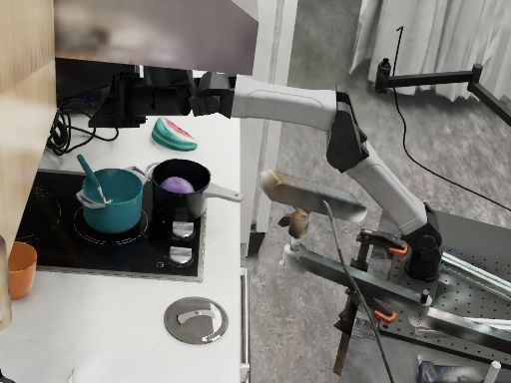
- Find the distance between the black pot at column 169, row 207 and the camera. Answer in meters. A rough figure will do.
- Around 1.6 m.
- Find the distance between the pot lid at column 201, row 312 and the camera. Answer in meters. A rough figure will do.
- Around 1.5 m.
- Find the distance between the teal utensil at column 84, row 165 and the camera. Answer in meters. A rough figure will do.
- Around 1.6 m.
